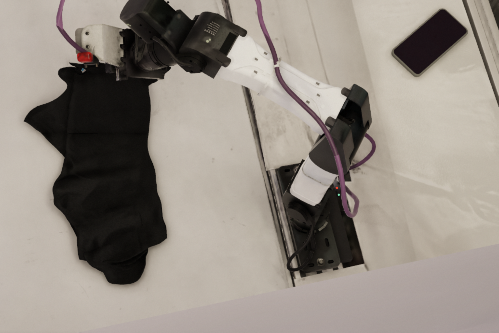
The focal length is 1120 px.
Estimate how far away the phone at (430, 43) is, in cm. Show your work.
Real span ≈ 7.5 cm
Opposite edges: (417, 28), (442, 56)
Span in pixels = sqrt((442 - 417)^2 + (56 - 28)^2) = 38 px
Distance from the camera = focal length * real span / span in pixels = 1120 * 7.5 / 38 = 221.1 cm
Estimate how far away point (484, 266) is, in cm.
125.0
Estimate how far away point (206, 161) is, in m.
2.074
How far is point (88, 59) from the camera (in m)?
1.657
